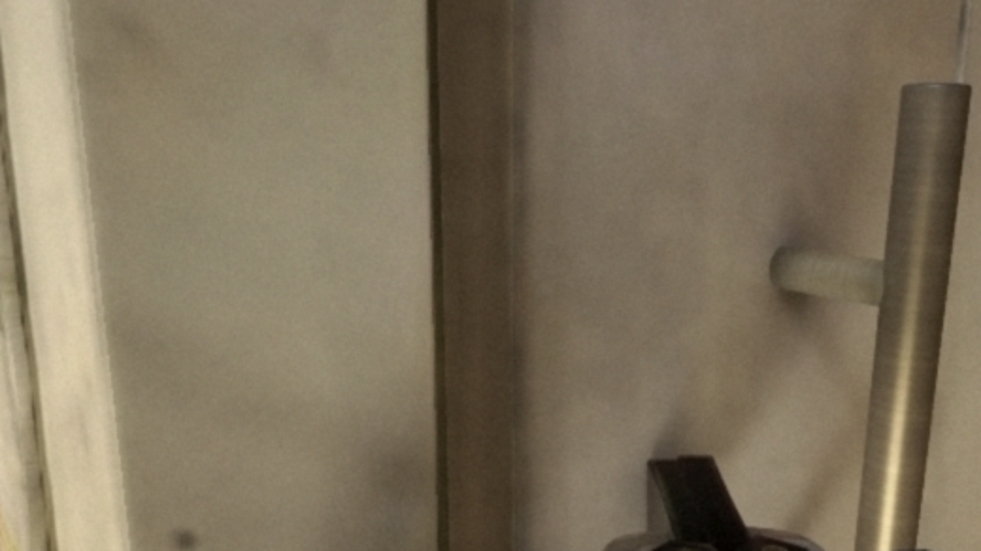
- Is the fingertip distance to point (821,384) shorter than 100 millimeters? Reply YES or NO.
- YES.
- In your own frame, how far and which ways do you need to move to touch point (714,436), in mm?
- 9 millimeters right, 8 millimeters up, 13 millimeters forward.
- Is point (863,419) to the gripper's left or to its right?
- Right.
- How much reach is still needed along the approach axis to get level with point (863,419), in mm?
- 54 millimeters.
